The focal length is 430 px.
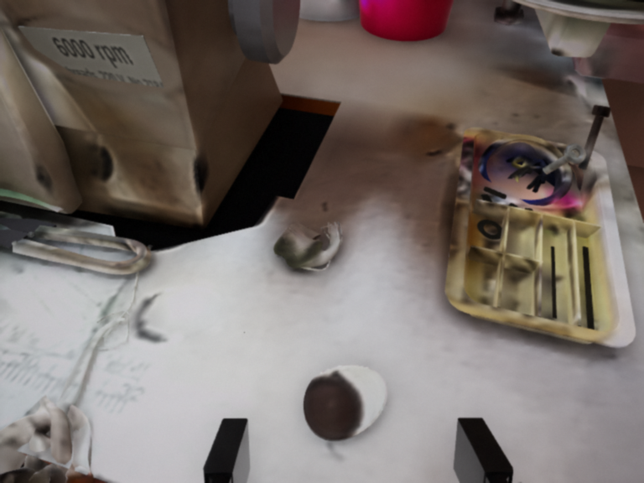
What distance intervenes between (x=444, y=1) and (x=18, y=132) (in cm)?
35.3

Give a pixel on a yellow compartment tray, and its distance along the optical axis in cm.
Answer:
(512, 269), 21.8 cm

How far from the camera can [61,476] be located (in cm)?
16.0

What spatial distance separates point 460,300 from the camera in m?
0.19

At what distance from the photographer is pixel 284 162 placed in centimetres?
30.3

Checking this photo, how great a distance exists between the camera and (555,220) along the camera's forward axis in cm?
23.1

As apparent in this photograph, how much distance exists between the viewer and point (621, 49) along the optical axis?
0.33 metres

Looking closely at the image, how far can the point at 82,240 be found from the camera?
0.747 feet

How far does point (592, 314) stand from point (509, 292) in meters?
0.04

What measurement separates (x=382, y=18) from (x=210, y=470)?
398mm

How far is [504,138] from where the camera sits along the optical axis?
0.28 m

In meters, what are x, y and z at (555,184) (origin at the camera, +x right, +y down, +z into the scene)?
(0.142, -0.035, 0.261)

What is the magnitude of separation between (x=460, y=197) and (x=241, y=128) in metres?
0.14

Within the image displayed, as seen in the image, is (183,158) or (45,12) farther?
(183,158)

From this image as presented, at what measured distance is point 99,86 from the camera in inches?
8.02

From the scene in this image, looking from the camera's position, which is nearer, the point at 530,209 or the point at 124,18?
the point at 124,18

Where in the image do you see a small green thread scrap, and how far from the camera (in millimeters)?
(294, 253), 221 millimeters

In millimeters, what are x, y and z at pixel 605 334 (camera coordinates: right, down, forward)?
(119, 39, 180)

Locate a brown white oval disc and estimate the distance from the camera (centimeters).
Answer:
(357, 393), 17.5 centimeters

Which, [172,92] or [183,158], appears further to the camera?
[183,158]
